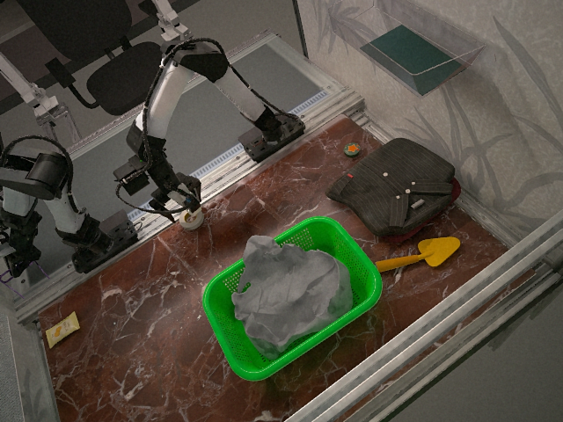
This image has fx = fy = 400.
> Estimate the camera's range to the yellow toy shovel seen at (445, 245).
Options: 0.262 metres | 0.499 metres | 0.951 metres | 0.137 metres
0.951 metres
> The gray crumpled cloth seen at (274, 321) is how far from the camera?
Options: 0.912 metres | 1.547 metres
0.912 metres
> Checking: how far is the green plastic basket seen at (223, 309) from my camera right now?
Options: 0.527 metres | 0.971 metres | 0.286 metres
0.971 metres
> What's the depth to the white tape roll seen at (189, 227)?
Options: 5.383 metres | 3.219 metres | 1.151 metres | 1.925 metres
1.151 metres
> What is the depth value of the clear plastic tray seen at (354, 16)?
Options: 0.954 metres | 1.719 metres | 0.530 metres
0.954 metres
